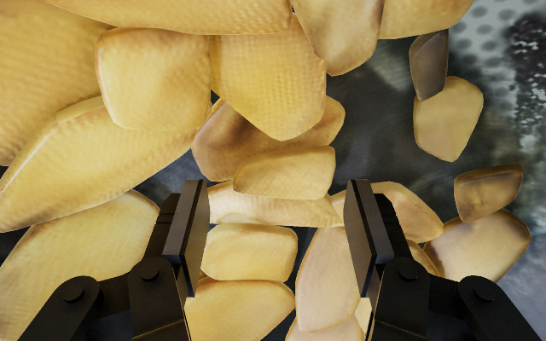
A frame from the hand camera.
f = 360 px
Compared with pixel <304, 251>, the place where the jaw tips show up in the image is higher.
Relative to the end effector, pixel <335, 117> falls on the right.
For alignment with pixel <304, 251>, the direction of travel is right.
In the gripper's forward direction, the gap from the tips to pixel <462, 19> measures 0.3 inches.
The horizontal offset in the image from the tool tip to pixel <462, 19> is 2.1 inches to the right.
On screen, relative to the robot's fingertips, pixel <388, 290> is lower.
